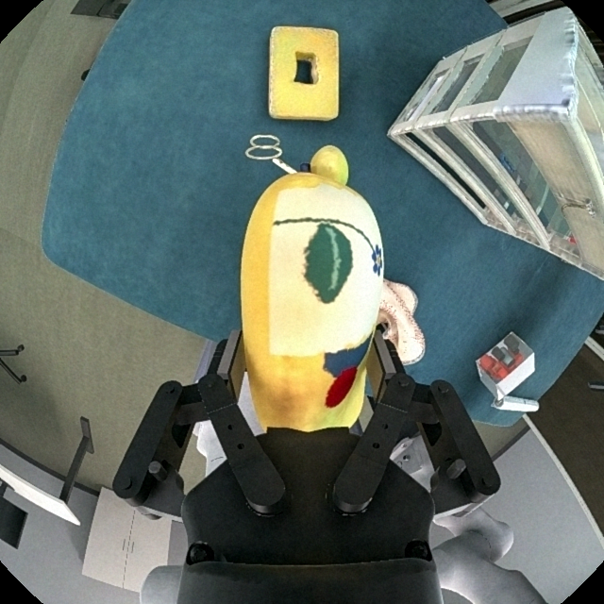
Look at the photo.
Is it the yellow sponge near <324, 99> or the surface at <277, 366> that's closer to the camera?
Answer: The surface at <277, 366>.
Is the surface at <373, 427> nearer to the camera than the clear box near <495, 365>, or the other way round?
Answer: The surface at <373, 427>.
What's the range from the camera to the surface at <312, 41> in cm?
Answer: Roughly 19.2 cm.
I want to know how far the clear box near <495, 365> is from the yellow sponge near <324, 99>. Use cm.
Answer: Roughly 54.9 cm.
need distance the surface at <79, 218> to the surface at <378, 517>
Use cm.
Answer: Roughly 42.6 cm.
Where along the depth axis is the surface at <282, 492>, counting from the camera in cm?
Answer: Roughly 6.5 cm.
How far does the surface at <475, 555> lie from the point of view of this shot in cm?
Answer: Roughly 28.2 cm.
